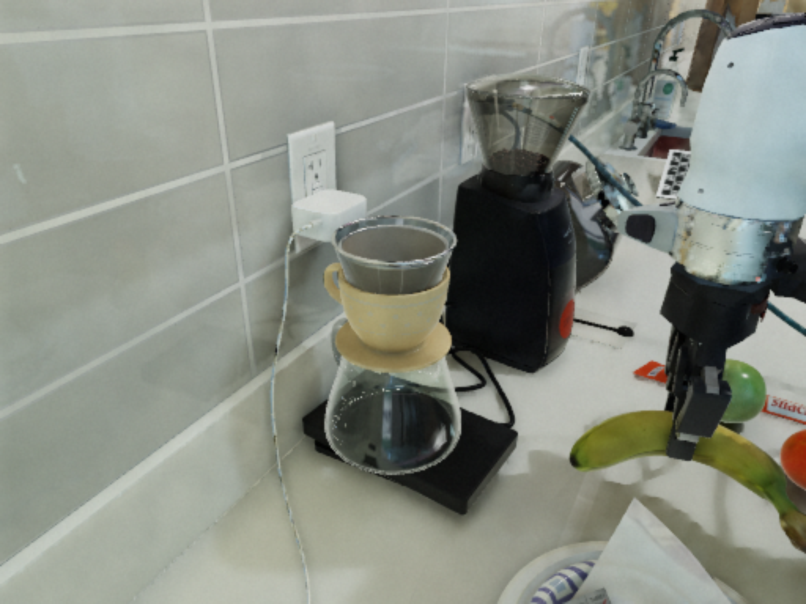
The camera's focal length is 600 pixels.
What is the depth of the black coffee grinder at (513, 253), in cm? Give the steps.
Real size ≈ 32.9 cm
Edge pixels: (506, 364), (525, 99)
Size in pixels = √((525 - 506)² + (364 - 99)²) = 266 px
Depth = focal length · real size / size in pixels = 600 · 32.9 / 266 = 74.2 cm
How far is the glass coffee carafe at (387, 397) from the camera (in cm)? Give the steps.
Real size ≈ 12.4 cm
Edge pixels: (330, 393), (457, 402)
Size in pixels = √((457 - 330)² + (402 - 393)²) = 127 px
Depth = focal length · real size / size in pixels = 600 · 12.4 / 127 = 58.6 cm
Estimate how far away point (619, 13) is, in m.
1.599
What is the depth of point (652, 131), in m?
2.077
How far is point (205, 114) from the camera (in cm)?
44.8
